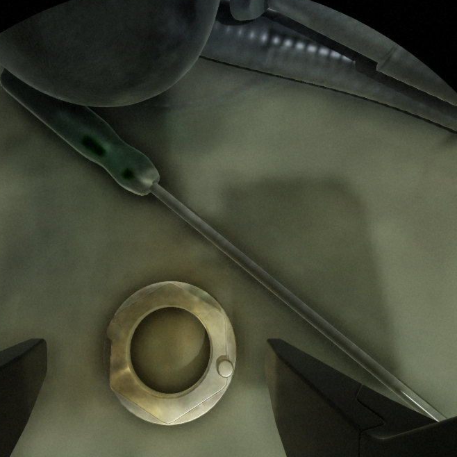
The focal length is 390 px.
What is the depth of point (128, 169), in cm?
14.7
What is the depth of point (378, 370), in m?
0.130
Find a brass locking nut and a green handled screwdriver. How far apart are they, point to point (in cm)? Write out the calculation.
Brass locking nut: at (183, 402), depth ≈ 12.2 cm
Green handled screwdriver: at (100, 146), depth ≈ 15.1 cm
Gap across the image ≈ 9.0 cm
Depth gap = 15.1 - 12.2 = 2.9 cm
Total distance = √(gap across the image² + depth gap²) = √(9.0² + 2.9²) = 9.5 cm
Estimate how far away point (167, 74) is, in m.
0.128
